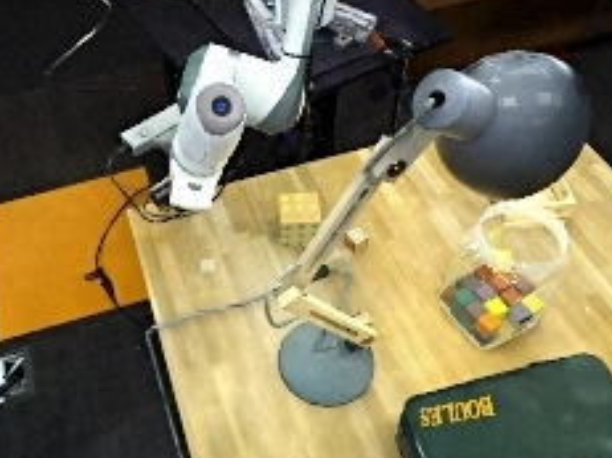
The desk lamp at (483, 123) has a depth from the camera of 1.9 ft.
The spot at pixel (17, 72) has a depth from the camera of 8.5 ft.
The spot at pixel (72, 348) has a depth from the camera of 5.6 ft.
The clear jar at (494, 311) has a depth from the camera of 2.9 ft.
The spot at pixel (494, 30) has a depth from the camera of 8.3 ft.
The light wood cube at (295, 226) has a depth from the camera of 3.4 ft.
Along the camera's viewing axis, the spot at pixel (91, 46) is 8.9 ft out.
